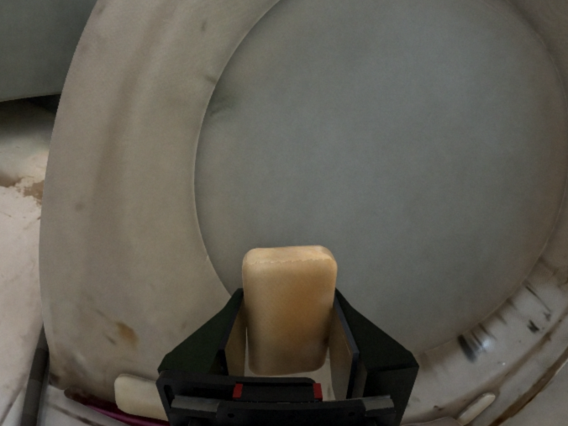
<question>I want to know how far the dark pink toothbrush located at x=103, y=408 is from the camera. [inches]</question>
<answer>Around 7.4 in.</answer>
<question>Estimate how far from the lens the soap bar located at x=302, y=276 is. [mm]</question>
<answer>Roughly 143 mm.</answer>
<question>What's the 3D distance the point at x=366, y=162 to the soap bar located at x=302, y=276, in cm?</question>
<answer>The distance is about 11.7 cm.</answer>
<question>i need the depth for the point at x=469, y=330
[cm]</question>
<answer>Estimated at 31.1 cm.</answer>
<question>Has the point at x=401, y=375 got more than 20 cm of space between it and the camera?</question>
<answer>no</answer>
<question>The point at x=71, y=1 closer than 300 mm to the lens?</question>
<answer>no</answer>
